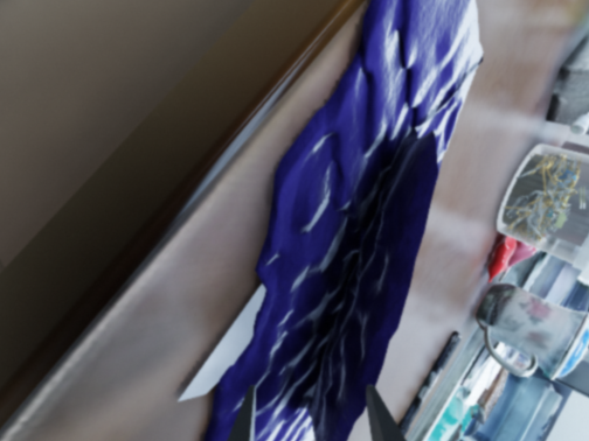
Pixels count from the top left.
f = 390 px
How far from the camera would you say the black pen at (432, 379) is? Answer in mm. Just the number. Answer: 431
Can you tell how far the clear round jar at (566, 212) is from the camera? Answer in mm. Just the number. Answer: 322
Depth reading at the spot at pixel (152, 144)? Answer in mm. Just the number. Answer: 114
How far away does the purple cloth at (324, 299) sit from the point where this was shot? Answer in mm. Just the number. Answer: 164
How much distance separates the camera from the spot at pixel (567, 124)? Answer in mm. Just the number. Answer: 340
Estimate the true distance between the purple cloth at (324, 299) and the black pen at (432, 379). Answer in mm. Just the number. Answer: 332
